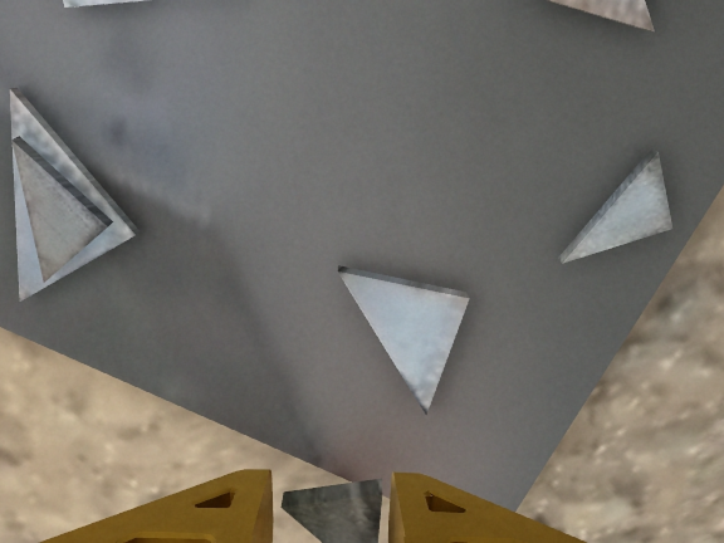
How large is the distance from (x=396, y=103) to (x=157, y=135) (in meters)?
0.047

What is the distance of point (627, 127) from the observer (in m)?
0.115

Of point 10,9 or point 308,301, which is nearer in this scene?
point 10,9

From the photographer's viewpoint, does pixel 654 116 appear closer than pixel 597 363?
Yes

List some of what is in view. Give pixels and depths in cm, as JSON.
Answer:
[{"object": "steel triangle offcut", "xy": [341, 518], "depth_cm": 8.8}]

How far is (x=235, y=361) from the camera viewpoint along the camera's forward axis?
0.452 ft

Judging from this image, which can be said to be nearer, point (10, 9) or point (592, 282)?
point (10, 9)

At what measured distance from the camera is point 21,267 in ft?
0.403

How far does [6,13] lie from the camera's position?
0.105 meters

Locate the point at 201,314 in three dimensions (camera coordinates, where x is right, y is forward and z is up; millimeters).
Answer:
(-36, 132, -10)

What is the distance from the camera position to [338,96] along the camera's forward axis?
11.2cm

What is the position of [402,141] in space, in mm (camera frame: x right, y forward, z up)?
(8, 116, 25)

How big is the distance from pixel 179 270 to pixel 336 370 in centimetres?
4.3

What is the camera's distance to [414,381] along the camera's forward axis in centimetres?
13.7

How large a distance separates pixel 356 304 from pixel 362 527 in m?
0.053

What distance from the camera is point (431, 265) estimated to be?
12.8cm

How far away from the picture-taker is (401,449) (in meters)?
0.150

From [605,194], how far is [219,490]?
91mm
